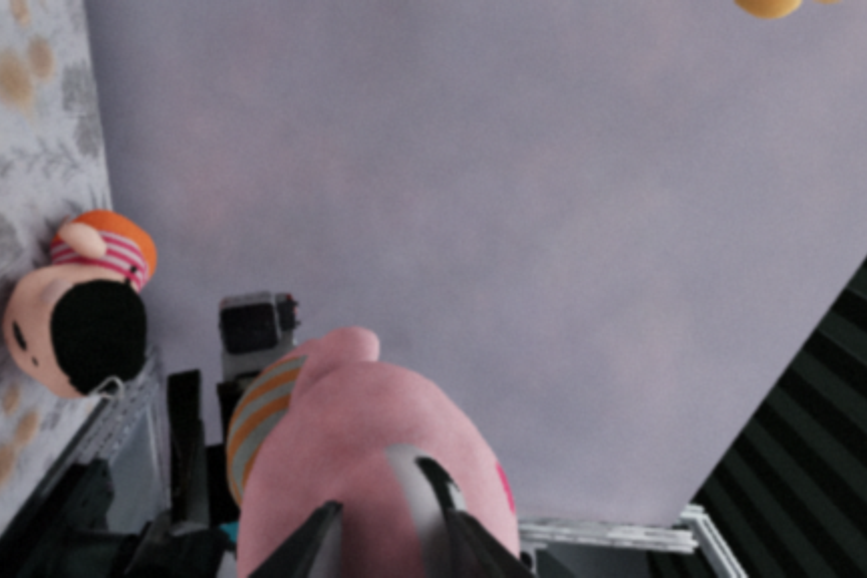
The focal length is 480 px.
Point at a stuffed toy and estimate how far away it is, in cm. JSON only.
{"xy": [63, 320], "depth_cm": 34.6}
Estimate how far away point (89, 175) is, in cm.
47.2
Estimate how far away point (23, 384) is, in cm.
41.2
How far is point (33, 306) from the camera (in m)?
0.348
